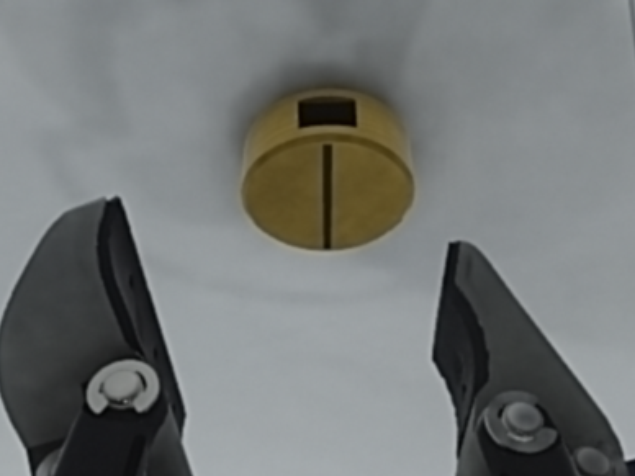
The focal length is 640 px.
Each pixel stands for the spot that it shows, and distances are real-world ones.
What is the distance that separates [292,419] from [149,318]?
20.2cm

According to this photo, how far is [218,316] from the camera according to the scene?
0.221m

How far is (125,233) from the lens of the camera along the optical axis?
97 millimetres

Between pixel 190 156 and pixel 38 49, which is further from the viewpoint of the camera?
pixel 190 156

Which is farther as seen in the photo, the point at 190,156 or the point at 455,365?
the point at 190,156

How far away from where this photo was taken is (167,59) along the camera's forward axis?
0.451 ft

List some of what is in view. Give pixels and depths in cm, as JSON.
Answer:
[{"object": "pendulum bob", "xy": [311, 139], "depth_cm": 13.4}]

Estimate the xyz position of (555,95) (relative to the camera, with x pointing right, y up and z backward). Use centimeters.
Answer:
(5.2, 3.1, -14.7)

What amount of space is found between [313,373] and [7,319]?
0.187 metres

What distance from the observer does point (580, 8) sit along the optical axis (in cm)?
13.0

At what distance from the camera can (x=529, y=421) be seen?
7.9 centimetres

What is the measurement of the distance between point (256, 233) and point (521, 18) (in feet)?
0.289

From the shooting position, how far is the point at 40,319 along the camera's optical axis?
0.263ft

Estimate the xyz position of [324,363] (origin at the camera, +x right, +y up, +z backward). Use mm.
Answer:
(3, -51, -250)

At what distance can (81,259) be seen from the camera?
86mm

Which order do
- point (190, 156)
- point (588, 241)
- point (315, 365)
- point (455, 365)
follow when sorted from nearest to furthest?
point (455, 365) → point (190, 156) → point (588, 241) → point (315, 365)

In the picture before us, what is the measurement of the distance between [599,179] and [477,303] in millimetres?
81

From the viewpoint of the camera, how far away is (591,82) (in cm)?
14.4
